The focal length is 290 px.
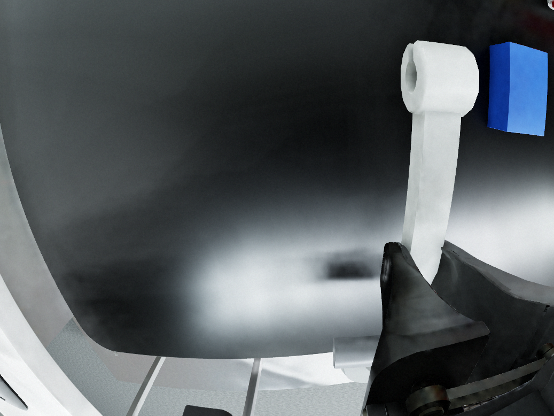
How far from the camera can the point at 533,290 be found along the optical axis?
57 millimetres

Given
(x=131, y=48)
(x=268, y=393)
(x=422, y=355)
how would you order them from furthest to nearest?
(x=268, y=393) → (x=131, y=48) → (x=422, y=355)

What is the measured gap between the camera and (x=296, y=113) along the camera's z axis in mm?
136

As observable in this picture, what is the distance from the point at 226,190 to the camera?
0.507 feet

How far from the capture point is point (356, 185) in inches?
5.75

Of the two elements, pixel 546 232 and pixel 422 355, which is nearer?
pixel 422 355

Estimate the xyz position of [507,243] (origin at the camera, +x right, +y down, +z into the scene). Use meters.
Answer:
(0.147, 0.025, 0.148)

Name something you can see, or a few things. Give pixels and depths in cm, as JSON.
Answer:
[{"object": "lever", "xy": [437, 121], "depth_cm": 8.2}, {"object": "blue block", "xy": [527, 64], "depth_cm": 9.3}]

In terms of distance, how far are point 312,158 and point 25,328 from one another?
317mm

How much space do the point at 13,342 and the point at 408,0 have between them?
403mm

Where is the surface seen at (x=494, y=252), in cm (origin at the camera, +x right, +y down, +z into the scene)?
(13.8, 3.0, 15.1)

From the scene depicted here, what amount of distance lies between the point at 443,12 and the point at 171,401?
6.290 feet

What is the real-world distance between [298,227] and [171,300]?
0.104 m

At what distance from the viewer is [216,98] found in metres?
0.138

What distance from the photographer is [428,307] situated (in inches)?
2.38

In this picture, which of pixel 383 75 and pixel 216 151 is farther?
pixel 216 151

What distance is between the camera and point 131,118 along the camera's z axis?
146mm

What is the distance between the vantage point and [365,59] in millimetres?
123
